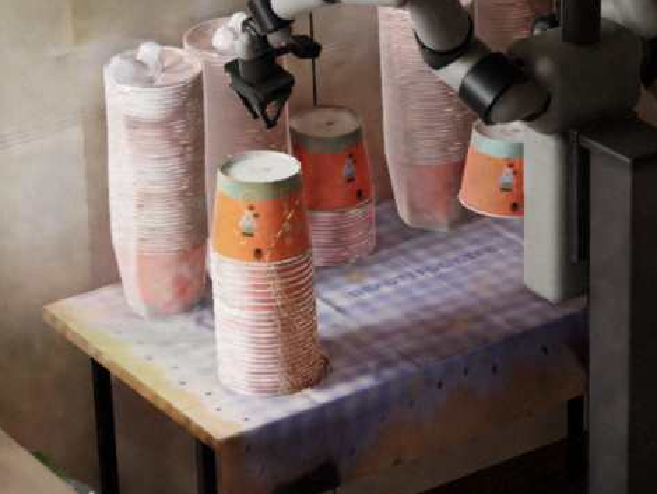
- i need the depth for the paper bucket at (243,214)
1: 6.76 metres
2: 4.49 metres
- 2
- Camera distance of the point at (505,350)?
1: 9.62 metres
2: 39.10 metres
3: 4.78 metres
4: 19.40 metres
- 3
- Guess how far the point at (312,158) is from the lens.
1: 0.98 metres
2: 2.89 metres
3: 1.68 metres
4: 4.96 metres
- 4
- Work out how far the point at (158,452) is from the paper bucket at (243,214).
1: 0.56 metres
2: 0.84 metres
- 2
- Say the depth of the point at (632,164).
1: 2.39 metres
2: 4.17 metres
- 2
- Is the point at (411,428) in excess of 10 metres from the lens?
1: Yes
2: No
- 2
